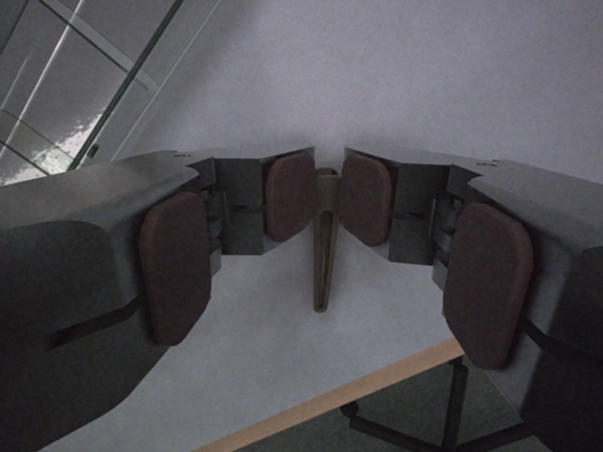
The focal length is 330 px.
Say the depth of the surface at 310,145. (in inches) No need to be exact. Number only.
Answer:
5
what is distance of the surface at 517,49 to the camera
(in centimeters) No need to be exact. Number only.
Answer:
15
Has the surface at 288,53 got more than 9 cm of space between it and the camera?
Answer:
yes
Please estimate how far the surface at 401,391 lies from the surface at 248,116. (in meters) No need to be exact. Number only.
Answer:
1.13
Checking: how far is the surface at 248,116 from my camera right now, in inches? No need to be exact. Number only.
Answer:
6
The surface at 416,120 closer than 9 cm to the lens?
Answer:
no
